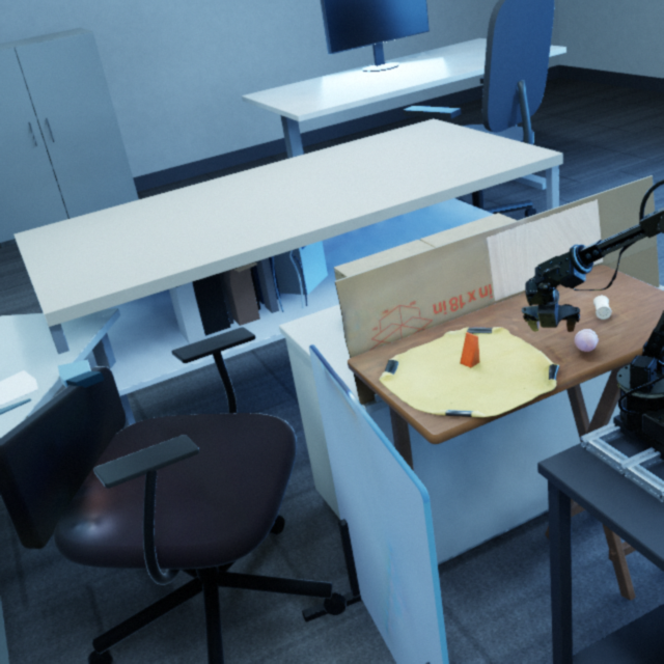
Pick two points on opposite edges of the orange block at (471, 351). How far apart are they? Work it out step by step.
Physical size ≈ 6.3 cm
Opposite edges: (468, 367), (475, 335)
Size in the image = √((475 - 468)² + (367 - 335)²) = 33 px
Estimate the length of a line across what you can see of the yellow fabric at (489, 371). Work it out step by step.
Physical size ≈ 32.5 cm
Opposite edges: (381, 375), (557, 369)
Size in the image = √((557 - 381)² + (375 - 369)²) = 176 px
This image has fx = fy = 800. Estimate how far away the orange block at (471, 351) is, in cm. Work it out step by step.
Distance from the camera = focal length × physical size / size in the image = 800 × 6.3 / 33 = 152.7 cm
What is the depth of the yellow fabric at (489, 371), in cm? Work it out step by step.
Distance from the camera = focal length × physical size / size in the image = 800 × 32.5 / 176 = 147.7 cm
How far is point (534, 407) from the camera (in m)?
1.920
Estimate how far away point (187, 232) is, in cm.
234.0
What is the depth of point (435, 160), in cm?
261.2
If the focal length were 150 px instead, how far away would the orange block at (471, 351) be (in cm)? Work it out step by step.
Distance from the camera = focal length × physical size / size in the image = 150 × 6.3 / 33 = 28.6 cm
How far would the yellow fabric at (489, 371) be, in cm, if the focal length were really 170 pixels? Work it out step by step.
Distance from the camera = focal length × physical size / size in the image = 170 × 32.5 / 176 = 31.4 cm
